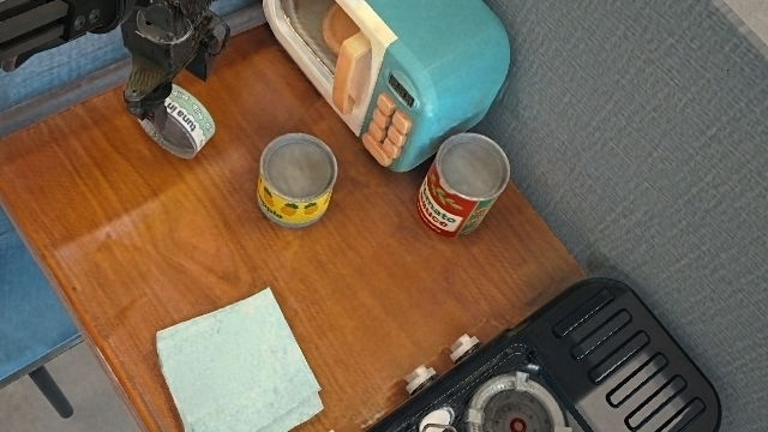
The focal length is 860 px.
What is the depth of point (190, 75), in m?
0.82
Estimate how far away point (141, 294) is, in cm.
72.2
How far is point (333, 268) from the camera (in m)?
0.76
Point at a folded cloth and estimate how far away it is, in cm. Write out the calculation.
Pixel: (253, 346)
Edges: (174, 400), (301, 350)
Span in the image = sqrt((301 - 174)**2 + (400 - 350)**2) = 136 px
Physical span ~ 11.0 cm
Depth = focal length * physical span / span in the image = 860 * 11.0 / 136 = 69.6 cm
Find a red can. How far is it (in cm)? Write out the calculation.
Pixel: (472, 159)
Edges: (430, 229), (491, 139)
Span in the image = sqrt((491 - 430)**2 + (229 - 139)**2) = 109 px
Physical span ~ 10.2 cm
Depth = focal length * physical span / span in the image = 860 * 10.2 / 109 = 80.5 cm
